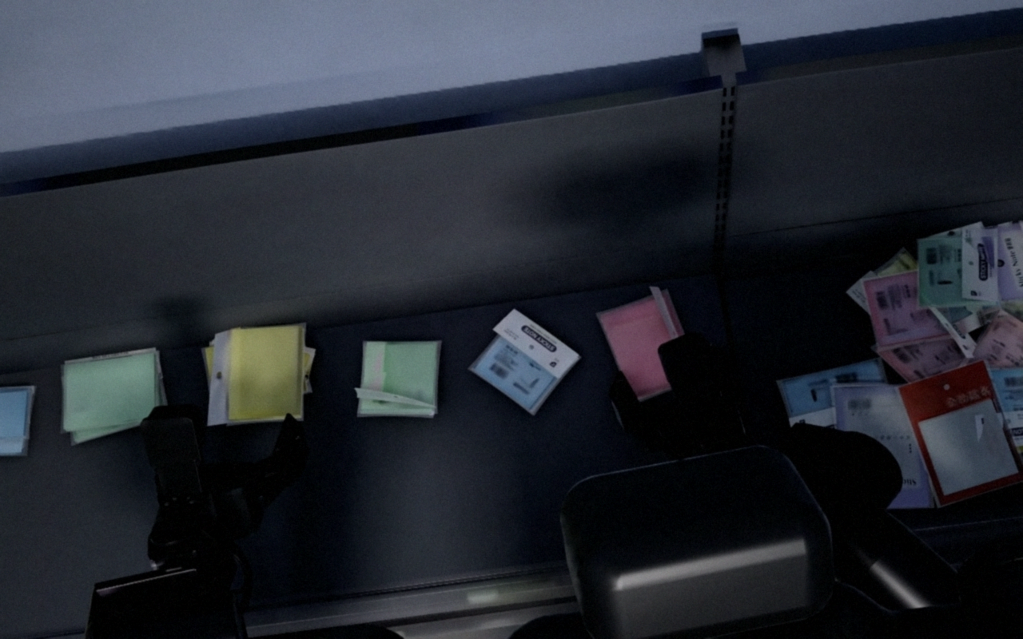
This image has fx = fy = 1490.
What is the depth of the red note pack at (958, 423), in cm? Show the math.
True size ≈ 12.8 cm
Edge pixels: (940, 373), (984, 493)
Size in the image = √((984 − 940)² + (493 − 373)²) = 128 px
Depth = focal length × true size / size in the image = 1490 × 12.8 / 128 = 149.0 cm
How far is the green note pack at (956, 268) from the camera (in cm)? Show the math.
True size ≈ 8.1 cm
Edge pixels: (916, 270), (997, 268)
Size in the image = √((997 − 916)² + (270 − 268)²) = 81 px
Depth = focal length × true size / size in the image = 1490 × 8.1 / 81 = 149.0 cm
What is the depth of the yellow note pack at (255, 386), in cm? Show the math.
True size ≈ 10.7 cm
Edge pixels: (255, 422), (257, 326)
Size in the image = √((257 − 255)² + (422 − 326)²) = 96 px
Depth = focal length × true size / size in the image = 1490 × 10.7 / 96 = 166.1 cm
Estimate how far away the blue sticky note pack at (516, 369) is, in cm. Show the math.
True size ≈ 8.2 cm
Edge pixels: (501, 391), (544, 329)
Size in the image = √((544 − 501)² + (391 − 329)²) = 75 px
Depth = focal length × true size / size in the image = 1490 × 8.2 / 75 = 162.9 cm
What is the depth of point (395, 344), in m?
1.614
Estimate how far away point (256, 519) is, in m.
1.378
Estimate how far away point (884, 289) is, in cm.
158.3
